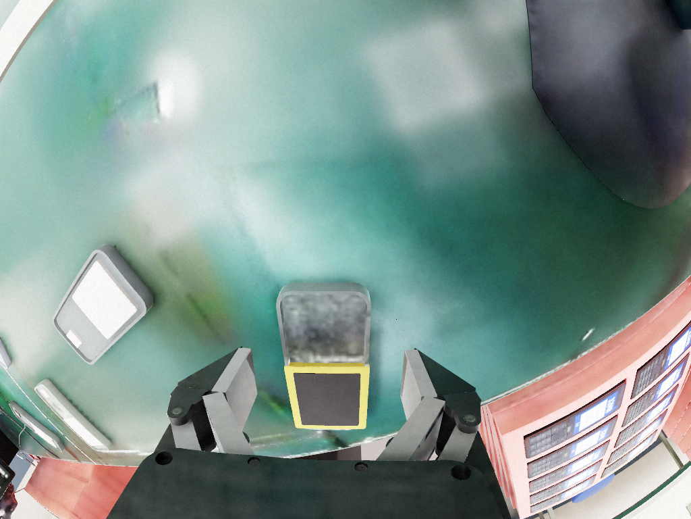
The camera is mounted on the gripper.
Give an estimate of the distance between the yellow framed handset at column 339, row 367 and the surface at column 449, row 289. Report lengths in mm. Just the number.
75
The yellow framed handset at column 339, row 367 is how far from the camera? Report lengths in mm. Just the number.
168
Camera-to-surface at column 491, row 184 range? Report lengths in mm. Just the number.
139
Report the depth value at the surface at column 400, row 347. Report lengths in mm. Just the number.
179
